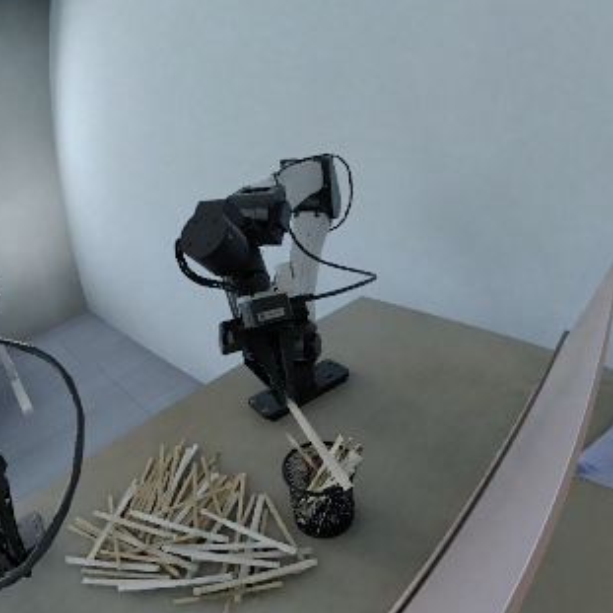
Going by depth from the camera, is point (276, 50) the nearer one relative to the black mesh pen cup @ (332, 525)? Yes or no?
No
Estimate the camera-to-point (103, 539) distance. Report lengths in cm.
44.6 cm
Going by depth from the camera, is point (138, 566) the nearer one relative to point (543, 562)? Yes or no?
No
